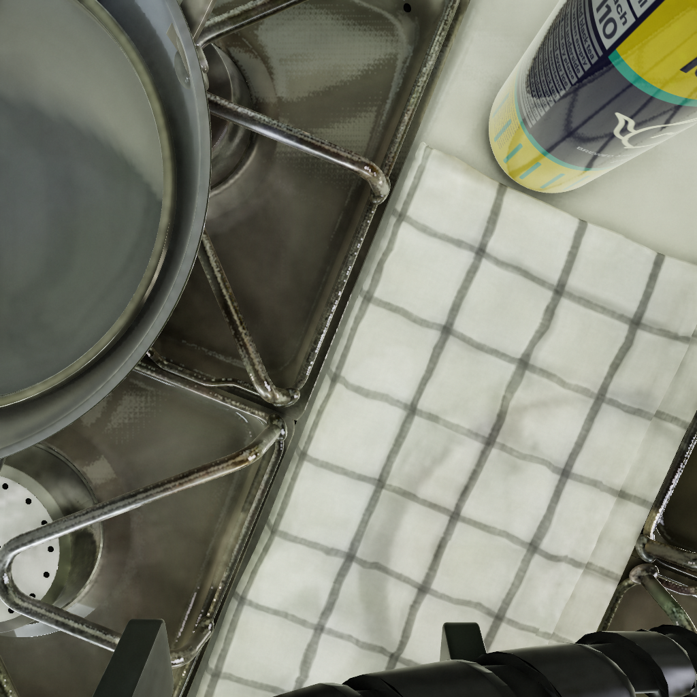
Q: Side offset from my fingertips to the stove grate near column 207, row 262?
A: Left: 4.7 cm.
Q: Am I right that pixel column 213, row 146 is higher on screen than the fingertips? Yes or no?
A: Yes.
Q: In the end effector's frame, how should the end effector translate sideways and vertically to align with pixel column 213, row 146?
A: Left: 5.0 cm / up: 10.5 cm.
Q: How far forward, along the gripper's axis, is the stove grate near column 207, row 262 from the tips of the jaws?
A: 12.0 cm.
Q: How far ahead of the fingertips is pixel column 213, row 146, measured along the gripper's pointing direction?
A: 15.9 cm.
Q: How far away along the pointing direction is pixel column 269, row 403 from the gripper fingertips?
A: 13.6 cm.
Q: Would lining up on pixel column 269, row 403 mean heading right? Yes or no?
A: No.
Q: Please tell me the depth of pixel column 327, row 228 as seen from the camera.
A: 26.5 cm.
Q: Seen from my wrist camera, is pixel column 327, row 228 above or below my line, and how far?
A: Up: 6.7 cm.
